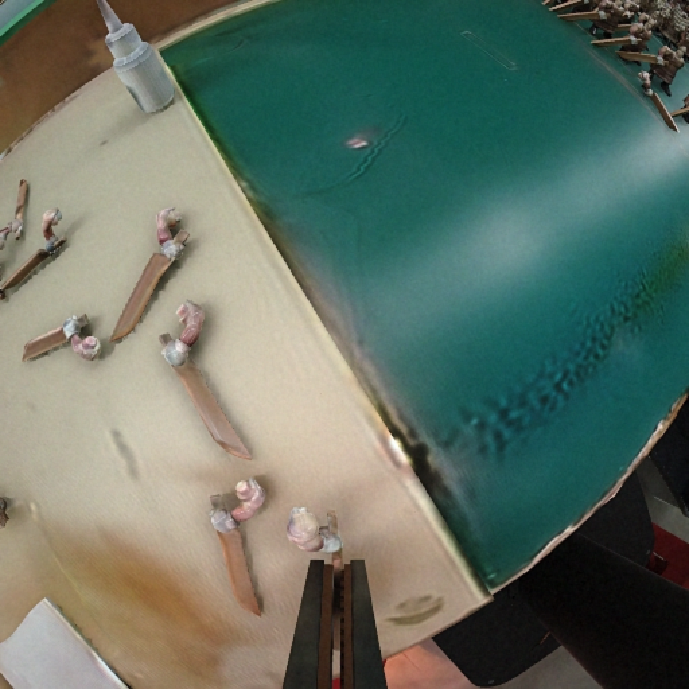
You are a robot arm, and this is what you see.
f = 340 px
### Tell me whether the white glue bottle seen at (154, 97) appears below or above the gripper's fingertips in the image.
Above

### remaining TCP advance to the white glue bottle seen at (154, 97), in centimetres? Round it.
10 centimetres

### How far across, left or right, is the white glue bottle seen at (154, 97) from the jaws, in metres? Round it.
Left: 0.11 metres

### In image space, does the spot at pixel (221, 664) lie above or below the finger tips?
Below

